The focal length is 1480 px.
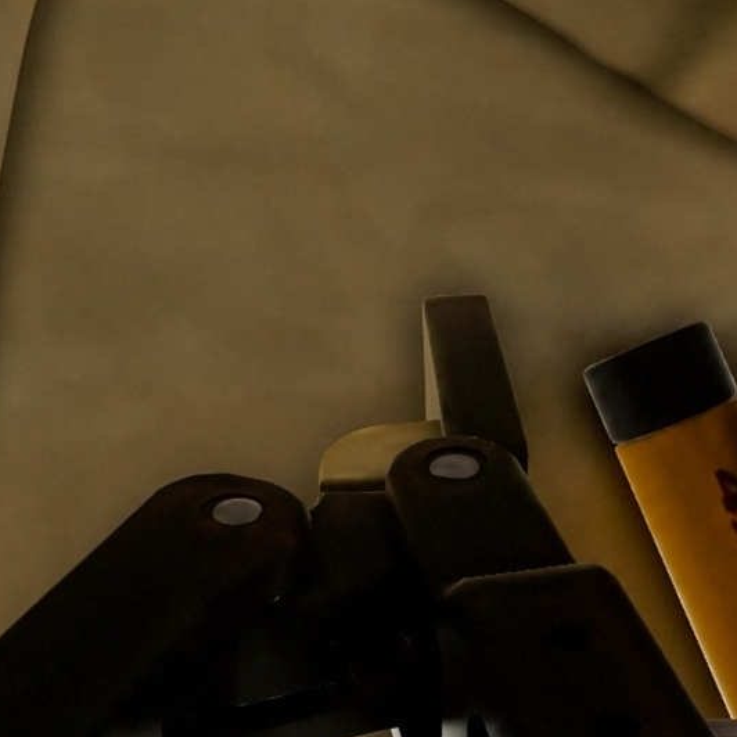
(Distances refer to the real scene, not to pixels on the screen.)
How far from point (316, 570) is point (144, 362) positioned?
0.063 meters

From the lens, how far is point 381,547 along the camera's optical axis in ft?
0.409

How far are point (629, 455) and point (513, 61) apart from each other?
0.175 ft

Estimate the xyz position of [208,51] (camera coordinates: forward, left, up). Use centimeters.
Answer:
(18.3, 2.0, 4.0)

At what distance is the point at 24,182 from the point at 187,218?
20 mm

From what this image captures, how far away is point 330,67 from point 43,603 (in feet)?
0.317

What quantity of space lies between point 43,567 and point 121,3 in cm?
7.0

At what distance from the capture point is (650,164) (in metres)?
0.189

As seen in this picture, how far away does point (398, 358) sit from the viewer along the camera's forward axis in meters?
0.182

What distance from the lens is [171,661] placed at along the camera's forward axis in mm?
106

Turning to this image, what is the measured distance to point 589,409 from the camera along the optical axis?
0.603ft

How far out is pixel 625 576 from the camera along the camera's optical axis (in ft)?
0.597

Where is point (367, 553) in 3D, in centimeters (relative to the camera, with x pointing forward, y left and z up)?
(12.4, 0.0, -1.5)

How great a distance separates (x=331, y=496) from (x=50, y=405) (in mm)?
56

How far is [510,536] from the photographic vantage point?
11.4 cm

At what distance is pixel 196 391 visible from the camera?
178 mm

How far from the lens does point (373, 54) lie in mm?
186

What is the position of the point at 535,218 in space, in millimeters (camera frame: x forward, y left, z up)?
(186, -21, 19)
